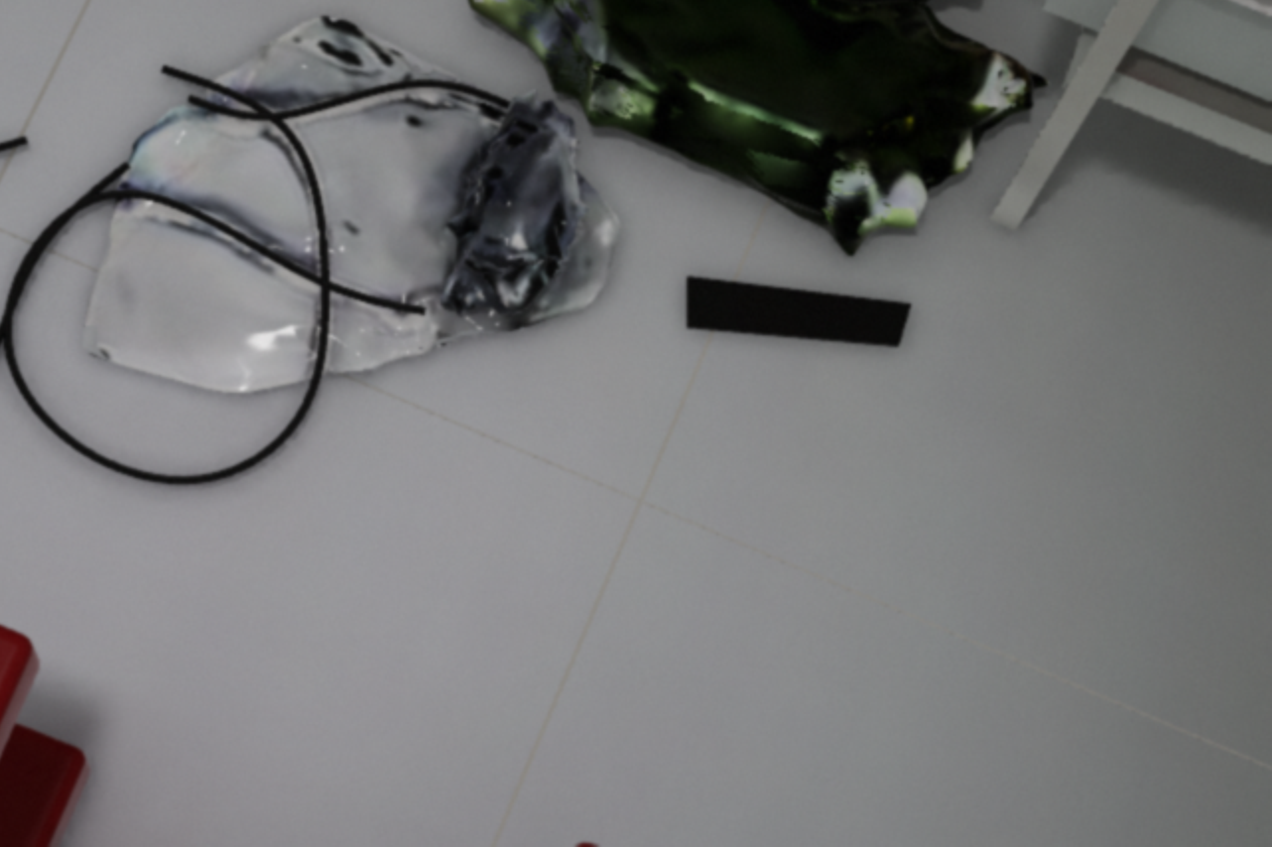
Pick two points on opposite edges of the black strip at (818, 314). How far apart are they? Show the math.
True size ≈ 10.3 cm
Edge pixels: (686, 302), (906, 322)
Apparent size = sqrt((906 - 686)^2 + (322 - 302)^2) = 221 px
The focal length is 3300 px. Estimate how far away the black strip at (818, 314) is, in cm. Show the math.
Depth = focal length * true size / apparent size = 3300 * 10.3 / 221 = 153.8 cm
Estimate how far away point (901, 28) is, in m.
1.515
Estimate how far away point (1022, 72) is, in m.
1.523
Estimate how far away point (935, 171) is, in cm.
152.1
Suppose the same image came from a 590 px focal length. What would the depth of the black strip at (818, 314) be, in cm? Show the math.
Depth = focal length * true size / apparent size = 590 * 10.3 / 221 = 27.5 cm
